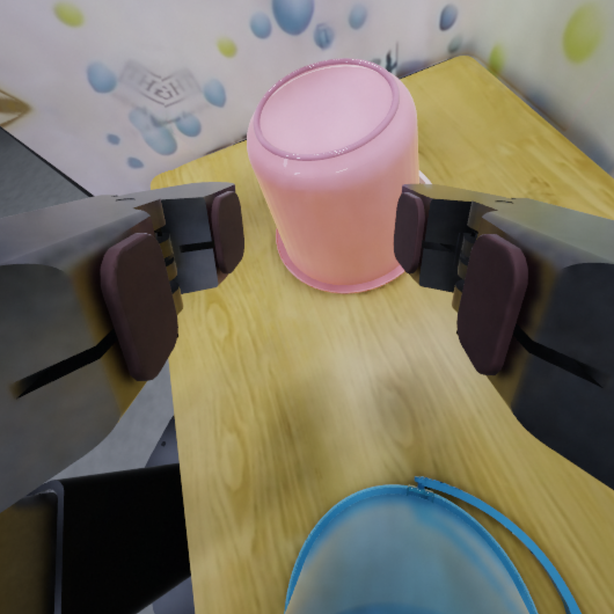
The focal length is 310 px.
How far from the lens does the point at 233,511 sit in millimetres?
326

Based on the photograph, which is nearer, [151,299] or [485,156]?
[151,299]

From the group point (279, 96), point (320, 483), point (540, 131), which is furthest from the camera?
point (540, 131)

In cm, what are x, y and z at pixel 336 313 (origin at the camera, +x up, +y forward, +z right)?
(-0.6, 37.4, 3.8)

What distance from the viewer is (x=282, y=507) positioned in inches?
12.41

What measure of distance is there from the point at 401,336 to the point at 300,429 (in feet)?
0.49

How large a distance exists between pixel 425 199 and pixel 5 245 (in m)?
0.11

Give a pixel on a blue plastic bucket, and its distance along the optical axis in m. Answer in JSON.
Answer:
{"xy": [440, 585], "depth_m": 0.155}

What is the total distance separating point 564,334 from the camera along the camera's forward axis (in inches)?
1.87

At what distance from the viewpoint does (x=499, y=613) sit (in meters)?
0.15

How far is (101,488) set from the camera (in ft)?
1.21

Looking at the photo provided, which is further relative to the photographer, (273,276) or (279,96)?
(273,276)

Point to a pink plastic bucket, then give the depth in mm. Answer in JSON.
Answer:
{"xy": [348, 117], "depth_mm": 249}

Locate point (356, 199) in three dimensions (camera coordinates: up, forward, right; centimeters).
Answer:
(9.4, 25.7, 4.4)

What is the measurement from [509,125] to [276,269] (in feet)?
1.30

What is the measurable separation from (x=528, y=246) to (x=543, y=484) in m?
0.32

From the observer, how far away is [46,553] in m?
0.31

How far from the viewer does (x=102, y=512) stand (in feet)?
1.18

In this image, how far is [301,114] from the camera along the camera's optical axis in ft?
0.87
